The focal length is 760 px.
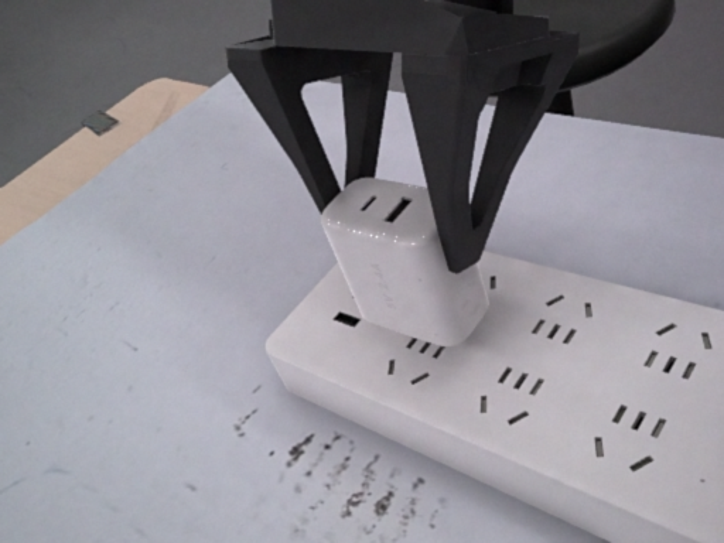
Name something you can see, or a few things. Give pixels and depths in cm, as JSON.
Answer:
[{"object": "white usb wall charger", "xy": [365, 243], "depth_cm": 25.4}]

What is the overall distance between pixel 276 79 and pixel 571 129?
227 mm

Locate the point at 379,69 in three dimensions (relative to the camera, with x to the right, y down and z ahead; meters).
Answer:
(0.006, -0.074, 0.280)

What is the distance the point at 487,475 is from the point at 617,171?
0.184 meters

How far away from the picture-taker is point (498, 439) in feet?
0.843

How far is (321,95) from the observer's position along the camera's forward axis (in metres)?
0.537

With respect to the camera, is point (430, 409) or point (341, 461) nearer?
point (430, 409)

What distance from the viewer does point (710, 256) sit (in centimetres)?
32.2

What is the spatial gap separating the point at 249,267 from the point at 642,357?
22.0cm

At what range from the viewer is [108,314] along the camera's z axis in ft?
1.383

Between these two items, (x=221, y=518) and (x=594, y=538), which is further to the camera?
(x=221, y=518)

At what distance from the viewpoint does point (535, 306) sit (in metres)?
0.296

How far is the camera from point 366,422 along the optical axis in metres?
0.306

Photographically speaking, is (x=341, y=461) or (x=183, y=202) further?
(x=183, y=202)

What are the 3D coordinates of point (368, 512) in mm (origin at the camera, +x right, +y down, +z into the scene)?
(2, 89, 282)

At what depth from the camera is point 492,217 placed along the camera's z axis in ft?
0.828

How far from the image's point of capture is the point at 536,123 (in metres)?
0.244

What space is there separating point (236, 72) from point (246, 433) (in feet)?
0.512
